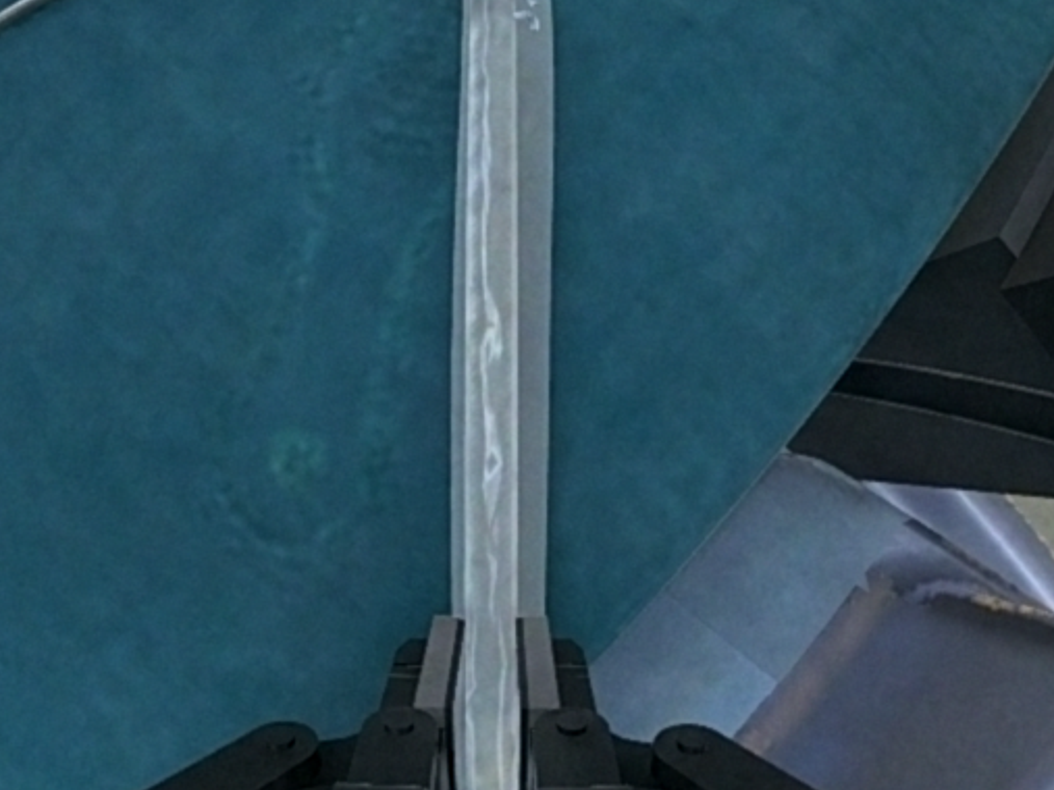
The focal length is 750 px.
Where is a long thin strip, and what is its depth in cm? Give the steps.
Pixel: (499, 335)
Endpoints: (451, 394), (548, 393)
Size in pixels = √((548 - 451)² + (394 - 393)²) = 97 px
True size ≈ 2.0 cm
Depth = focal length · true size / size in pixels = 750 · 2.0 / 97 = 15.5 cm
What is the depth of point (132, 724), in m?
0.171
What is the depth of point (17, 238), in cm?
17.1
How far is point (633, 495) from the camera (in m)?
0.182
